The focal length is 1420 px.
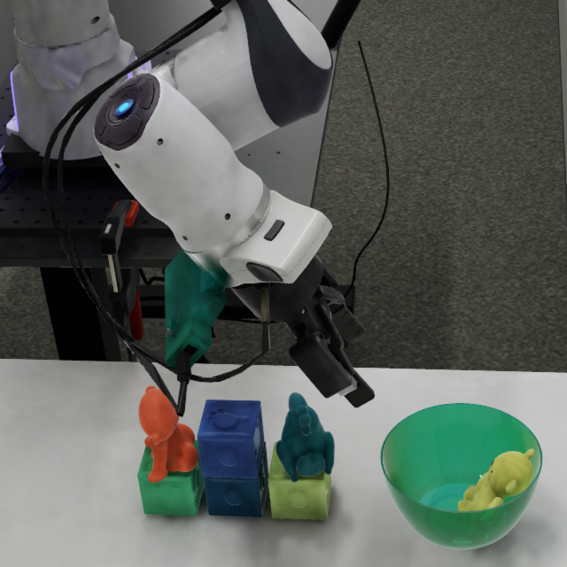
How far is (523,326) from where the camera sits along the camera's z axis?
8.674 feet

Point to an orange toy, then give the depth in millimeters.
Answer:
[167,456], 1376 millimeters

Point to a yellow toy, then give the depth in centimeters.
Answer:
(502, 470), 132.4 centimeters

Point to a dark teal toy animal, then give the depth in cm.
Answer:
(301, 431), 134.0 cm

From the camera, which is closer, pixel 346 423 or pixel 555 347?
pixel 346 423

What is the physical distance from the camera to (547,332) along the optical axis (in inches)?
103.28

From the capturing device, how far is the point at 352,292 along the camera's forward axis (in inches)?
101.41

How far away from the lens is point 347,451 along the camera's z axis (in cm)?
146.9

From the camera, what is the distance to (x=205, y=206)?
1.133 meters

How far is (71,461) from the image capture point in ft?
4.882

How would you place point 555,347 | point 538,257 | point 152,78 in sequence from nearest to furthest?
point 152,78, point 555,347, point 538,257

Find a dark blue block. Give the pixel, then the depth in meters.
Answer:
(220, 491), 1.388 meters

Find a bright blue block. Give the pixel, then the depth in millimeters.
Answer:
(229, 436), 1340 millimeters

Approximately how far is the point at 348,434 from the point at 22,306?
1.450 metres

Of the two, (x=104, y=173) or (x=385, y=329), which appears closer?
(x=104, y=173)

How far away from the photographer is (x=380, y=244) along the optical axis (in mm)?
2900

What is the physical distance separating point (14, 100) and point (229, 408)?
546 millimetres

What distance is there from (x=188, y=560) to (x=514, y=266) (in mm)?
1570

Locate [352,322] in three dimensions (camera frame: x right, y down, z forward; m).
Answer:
(0.064, 0.037, 1.322)

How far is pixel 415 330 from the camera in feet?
8.717

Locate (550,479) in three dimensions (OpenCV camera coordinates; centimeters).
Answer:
(26.5, 19.5, 141.3)

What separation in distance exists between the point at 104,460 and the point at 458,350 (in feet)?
4.023
